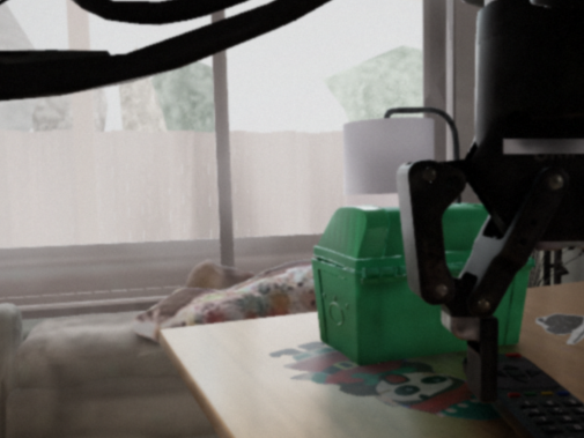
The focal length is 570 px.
The depth of pixel (197, 372) is 35cm.
Looking through the camera, pixel (553, 371) is about 34cm away.
Measured from the camera, the closer of pixel (489, 206) and pixel (59, 353) is pixel (489, 206).
The distance between the camera and pixel (468, 168) comes out to 24cm.
Judging by eye, pixel (174, 311) is 147cm from the camera.
